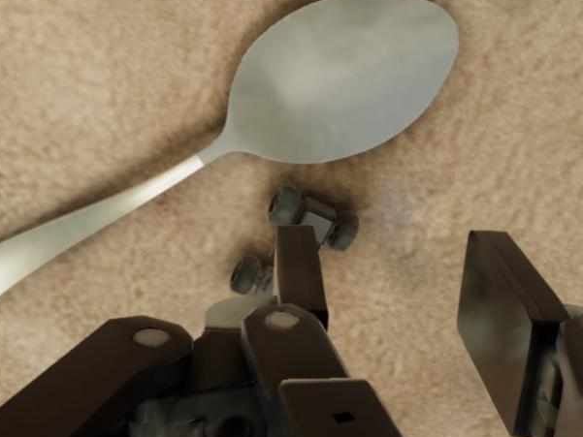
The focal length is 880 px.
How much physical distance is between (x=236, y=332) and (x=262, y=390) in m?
0.02

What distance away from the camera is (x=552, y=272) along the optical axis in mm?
277

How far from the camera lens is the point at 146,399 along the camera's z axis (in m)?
0.11

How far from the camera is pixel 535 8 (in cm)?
24.4

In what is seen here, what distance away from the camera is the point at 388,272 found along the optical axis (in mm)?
274

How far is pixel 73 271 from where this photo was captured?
0.27 meters

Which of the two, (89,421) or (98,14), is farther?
(98,14)

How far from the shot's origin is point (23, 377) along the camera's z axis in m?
0.28

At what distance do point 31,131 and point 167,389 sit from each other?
15.5 cm

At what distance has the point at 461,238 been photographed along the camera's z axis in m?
0.27

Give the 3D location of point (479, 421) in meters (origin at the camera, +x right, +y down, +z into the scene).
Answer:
(0.063, 0.068, 0.299)

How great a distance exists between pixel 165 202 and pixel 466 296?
11.8 cm

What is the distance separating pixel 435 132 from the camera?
0.842 ft

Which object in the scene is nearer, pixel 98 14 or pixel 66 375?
pixel 66 375

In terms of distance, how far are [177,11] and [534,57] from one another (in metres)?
0.10

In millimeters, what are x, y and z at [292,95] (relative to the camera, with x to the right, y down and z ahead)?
(0, -35, 249)

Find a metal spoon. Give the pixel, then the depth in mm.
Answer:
(304,84), 248 mm

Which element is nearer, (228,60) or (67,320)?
(228,60)
